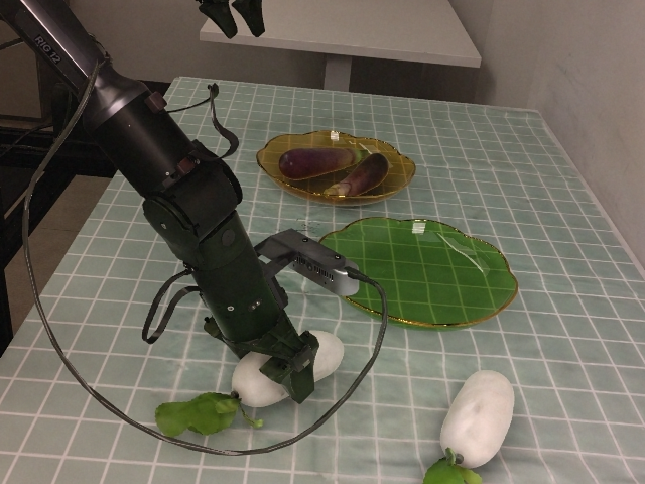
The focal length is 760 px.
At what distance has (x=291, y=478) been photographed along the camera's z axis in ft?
2.17

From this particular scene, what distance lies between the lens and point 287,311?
0.88 meters

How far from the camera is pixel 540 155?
1.38m

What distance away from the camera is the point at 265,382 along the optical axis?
0.71 metres

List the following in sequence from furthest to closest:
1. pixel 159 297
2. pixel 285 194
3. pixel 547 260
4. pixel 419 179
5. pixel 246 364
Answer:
pixel 419 179
pixel 285 194
pixel 547 260
pixel 246 364
pixel 159 297

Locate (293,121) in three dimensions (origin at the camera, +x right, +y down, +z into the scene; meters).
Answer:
(-0.054, -0.226, 1.419)

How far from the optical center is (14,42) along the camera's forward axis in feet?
1.92

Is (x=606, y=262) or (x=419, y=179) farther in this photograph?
(x=419, y=179)

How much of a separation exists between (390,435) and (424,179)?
1.979 feet

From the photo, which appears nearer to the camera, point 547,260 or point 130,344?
point 130,344

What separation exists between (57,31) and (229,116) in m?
0.87

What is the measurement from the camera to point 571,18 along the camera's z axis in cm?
148.6

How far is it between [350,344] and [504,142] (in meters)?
0.73

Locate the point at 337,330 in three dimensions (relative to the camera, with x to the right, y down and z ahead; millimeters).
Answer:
(17, 100, 859)

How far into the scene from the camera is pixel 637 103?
1.15m

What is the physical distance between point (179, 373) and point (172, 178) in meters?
0.27

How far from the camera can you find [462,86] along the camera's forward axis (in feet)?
8.33
